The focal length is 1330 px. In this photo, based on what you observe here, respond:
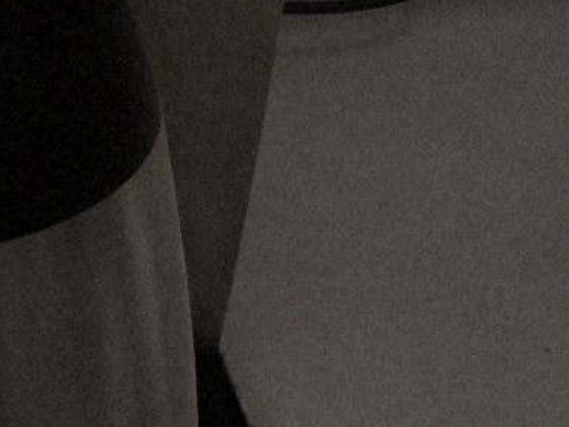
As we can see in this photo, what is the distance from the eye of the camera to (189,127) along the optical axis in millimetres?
370

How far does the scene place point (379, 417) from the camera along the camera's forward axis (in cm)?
44.8

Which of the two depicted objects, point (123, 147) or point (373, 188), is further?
point (373, 188)

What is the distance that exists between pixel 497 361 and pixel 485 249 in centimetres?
6.9

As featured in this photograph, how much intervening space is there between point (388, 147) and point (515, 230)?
0.246ft

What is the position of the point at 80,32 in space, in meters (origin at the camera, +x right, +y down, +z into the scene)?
(-0.041, -0.037, 0.269)

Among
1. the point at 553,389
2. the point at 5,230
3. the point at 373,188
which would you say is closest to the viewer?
the point at 5,230

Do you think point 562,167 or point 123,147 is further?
point 562,167

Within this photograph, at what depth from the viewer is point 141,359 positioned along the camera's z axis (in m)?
0.30

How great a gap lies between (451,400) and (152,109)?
0.20 meters

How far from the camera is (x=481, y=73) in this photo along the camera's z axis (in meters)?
0.66

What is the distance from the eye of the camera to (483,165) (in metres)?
0.59

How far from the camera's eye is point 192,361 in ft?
1.13

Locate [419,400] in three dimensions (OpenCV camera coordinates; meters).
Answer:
(0.046, 0.064, 0.457)

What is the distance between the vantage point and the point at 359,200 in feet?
1.82

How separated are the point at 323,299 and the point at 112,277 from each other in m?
0.22

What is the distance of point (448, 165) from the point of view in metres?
0.58

